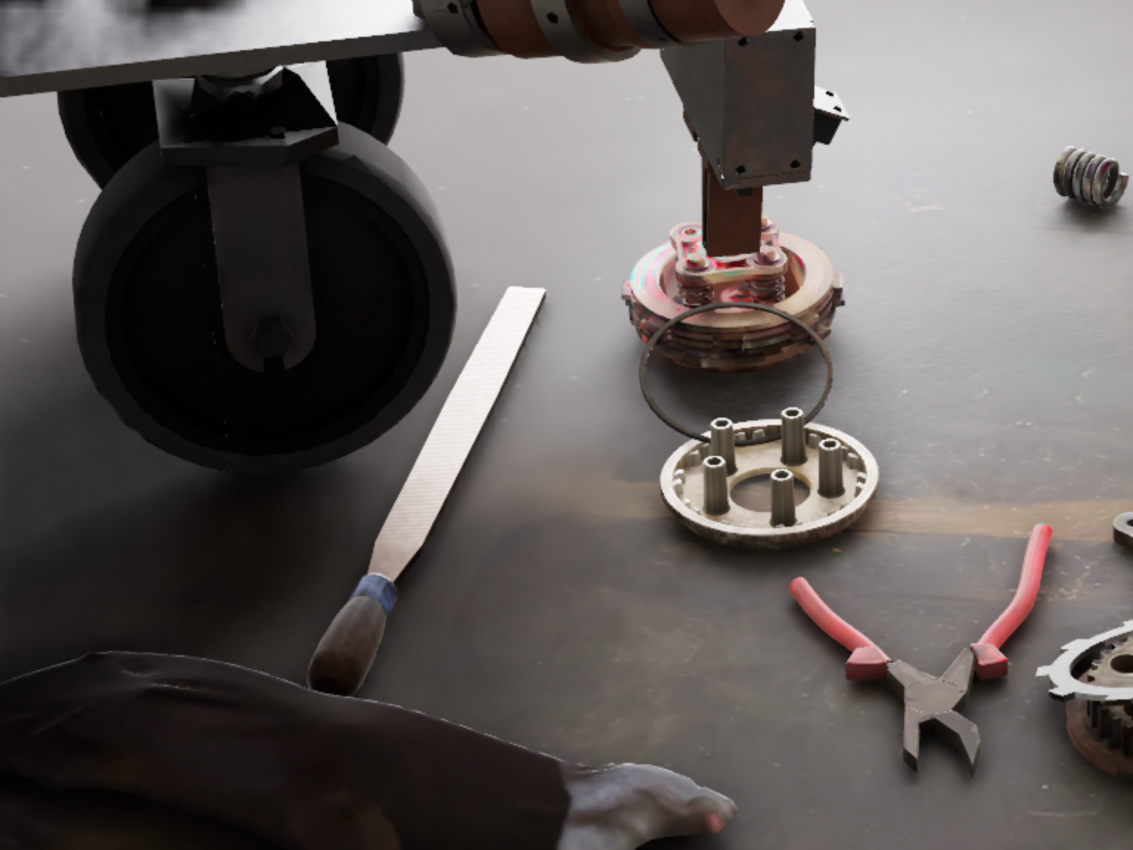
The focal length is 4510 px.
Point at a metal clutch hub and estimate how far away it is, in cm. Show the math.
Location: (841, 470)
Endpoints: (660, 496), (877, 464)
Size in the image = √((877 − 660)² + (496 − 464)²) = 219 px
Real size ≈ 10.9 cm
Depth = focal length × real size ÷ size in the image = 4510 × 10.9 ÷ 219 = 224.5 cm
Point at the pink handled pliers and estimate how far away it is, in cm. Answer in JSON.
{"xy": [921, 707], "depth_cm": 204.7}
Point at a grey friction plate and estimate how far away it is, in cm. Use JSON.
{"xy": [1068, 661], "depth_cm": 206.6}
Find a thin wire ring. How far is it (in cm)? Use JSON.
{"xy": [803, 326], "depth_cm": 229.8}
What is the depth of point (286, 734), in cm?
201.7
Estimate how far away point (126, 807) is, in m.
2.03
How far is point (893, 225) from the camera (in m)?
2.45
